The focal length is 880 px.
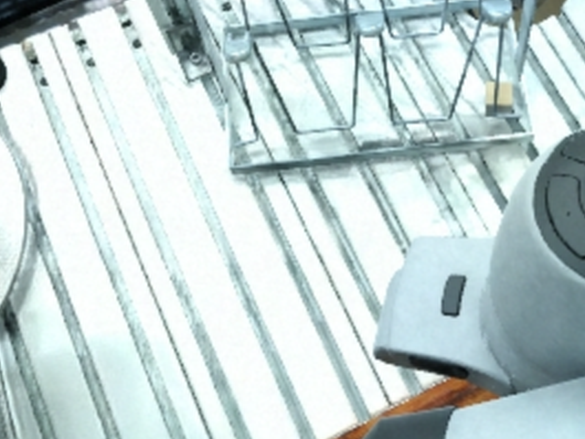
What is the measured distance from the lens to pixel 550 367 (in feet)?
1.109

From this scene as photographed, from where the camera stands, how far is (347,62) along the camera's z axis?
0.709 meters

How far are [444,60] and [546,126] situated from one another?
0.098m

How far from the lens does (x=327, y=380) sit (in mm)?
615

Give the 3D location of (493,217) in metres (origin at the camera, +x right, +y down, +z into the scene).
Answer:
(0.149, -0.002, 0.642)

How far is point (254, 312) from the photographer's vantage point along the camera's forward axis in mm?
654

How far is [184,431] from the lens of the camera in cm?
61.7

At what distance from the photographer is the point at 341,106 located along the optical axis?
2.279ft

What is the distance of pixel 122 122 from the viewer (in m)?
0.716

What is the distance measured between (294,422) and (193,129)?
244 millimetres

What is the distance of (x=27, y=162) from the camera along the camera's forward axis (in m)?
0.714

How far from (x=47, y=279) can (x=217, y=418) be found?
0.551ft

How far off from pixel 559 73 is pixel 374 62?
0.148 meters

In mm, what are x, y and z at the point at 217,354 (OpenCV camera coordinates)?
(-52, 95, 634)

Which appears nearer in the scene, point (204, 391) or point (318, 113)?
point (204, 391)

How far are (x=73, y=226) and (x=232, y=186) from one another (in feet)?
0.400

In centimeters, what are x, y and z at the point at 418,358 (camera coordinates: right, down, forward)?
(6.1, 6.7, 42.2)

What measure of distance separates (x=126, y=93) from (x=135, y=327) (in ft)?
0.626

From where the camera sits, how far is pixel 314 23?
71.5 centimetres
